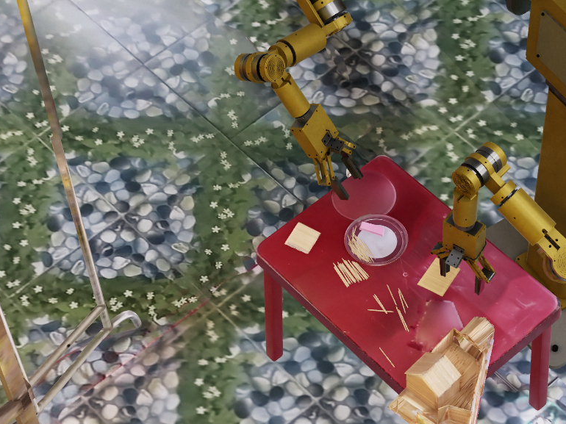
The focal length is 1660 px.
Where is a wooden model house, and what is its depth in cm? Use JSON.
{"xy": [451, 394], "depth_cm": 364.4}
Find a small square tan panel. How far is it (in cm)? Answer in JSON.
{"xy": [301, 235], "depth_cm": 392.3}
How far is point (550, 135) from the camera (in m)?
3.884
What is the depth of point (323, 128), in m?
3.751
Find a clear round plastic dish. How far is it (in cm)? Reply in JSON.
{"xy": [379, 246], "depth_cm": 389.4}
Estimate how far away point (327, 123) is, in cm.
376.0
